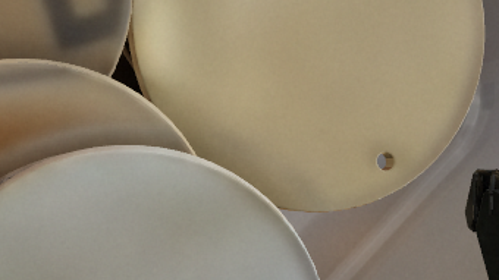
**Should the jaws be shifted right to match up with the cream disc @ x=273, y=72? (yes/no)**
yes

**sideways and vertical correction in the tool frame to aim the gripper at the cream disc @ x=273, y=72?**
0.7 inches to the right and 0.4 inches down.

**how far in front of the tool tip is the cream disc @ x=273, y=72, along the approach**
Approximately 1.6 inches.

